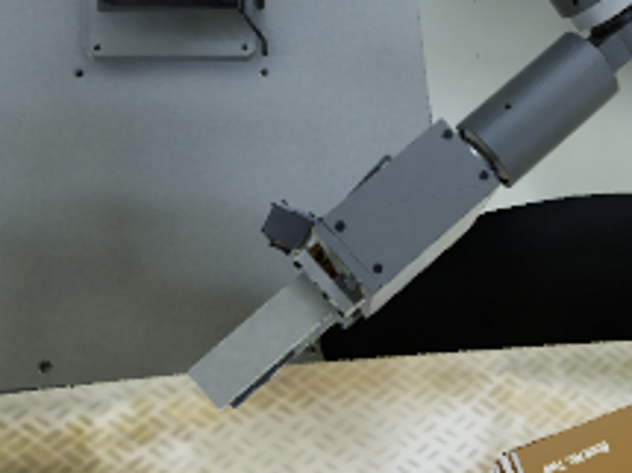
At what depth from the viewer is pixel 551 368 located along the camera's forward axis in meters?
0.709

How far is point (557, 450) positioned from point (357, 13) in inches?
30.20

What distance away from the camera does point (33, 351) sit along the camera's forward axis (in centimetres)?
112.1

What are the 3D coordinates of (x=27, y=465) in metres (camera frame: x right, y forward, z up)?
(-0.159, 0.673, -0.130)

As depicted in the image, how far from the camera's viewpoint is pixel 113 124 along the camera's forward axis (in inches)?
47.39

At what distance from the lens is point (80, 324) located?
113.2 centimetres

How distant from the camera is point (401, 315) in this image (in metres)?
0.837

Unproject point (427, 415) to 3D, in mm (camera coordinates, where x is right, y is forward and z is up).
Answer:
(70, 694, -112)

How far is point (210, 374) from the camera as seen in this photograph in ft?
1.854

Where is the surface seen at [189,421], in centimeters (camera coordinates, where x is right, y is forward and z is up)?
(-7.2, 68.6, -11.0)

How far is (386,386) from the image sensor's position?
0.699 metres

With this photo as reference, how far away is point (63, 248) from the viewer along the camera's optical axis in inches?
45.53

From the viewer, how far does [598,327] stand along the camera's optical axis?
92.4 centimetres
